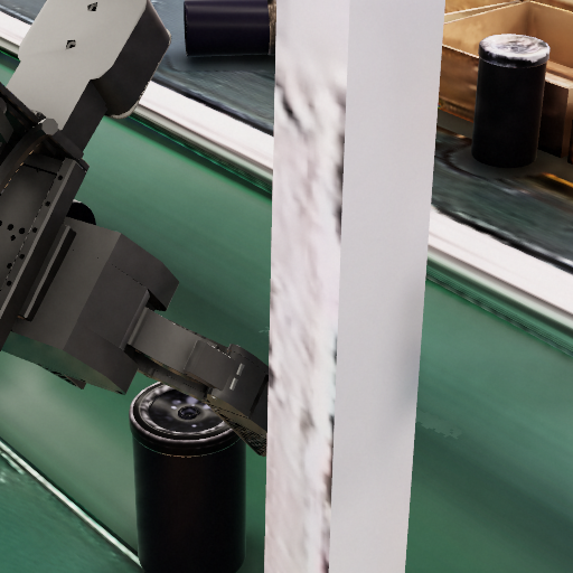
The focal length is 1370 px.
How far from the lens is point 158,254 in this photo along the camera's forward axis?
1.09m

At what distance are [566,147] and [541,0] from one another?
287 mm

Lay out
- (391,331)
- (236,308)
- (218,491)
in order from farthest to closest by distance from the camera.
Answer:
(236,308) → (218,491) → (391,331)

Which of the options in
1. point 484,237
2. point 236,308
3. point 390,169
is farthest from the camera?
point 484,237

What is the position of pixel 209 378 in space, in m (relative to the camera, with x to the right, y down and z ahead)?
(-0.033, 0.039, 0.584)

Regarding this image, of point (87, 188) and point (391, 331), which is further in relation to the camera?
point (87, 188)

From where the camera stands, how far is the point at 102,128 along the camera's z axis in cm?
132.3

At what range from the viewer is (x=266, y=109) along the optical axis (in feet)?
4.50

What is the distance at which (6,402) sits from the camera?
90.7 centimetres

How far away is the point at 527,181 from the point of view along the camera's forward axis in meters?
1.23

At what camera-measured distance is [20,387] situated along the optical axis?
92.2 centimetres

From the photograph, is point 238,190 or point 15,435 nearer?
point 15,435

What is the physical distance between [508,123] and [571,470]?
0.46 meters

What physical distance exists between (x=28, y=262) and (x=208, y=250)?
554 mm

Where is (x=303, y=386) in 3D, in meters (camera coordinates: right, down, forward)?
(0.007, 0.039, 0.529)

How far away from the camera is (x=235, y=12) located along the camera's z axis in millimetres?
1469

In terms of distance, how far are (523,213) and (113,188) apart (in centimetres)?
35.6

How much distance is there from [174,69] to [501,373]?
656mm

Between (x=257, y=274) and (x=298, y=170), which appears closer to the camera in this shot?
(x=298, y=170)

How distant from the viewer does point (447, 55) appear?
1.35 meters

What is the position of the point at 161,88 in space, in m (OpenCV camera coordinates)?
(-0.128, -0.202, 1.401)

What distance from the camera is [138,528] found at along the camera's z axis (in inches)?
29.64

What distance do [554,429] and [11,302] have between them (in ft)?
1.48
